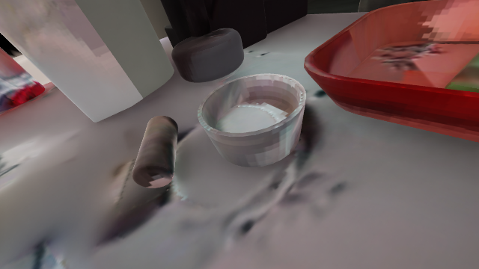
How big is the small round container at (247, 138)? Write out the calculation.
Actual size: about 4.4 cm
Edges: (198, 120), (302, 120)
Size in the image = 302 - 198 = 104 px
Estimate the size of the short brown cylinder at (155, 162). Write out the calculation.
Actual size: about 3.9 cm
Edges: (148, 187), (170, 118)
Size in the image = sqrt((170 - 148)^2 + (187 - 118)^2) = 72 px
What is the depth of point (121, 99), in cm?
14.9
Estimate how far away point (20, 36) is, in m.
0.10
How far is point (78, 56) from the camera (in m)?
0.12
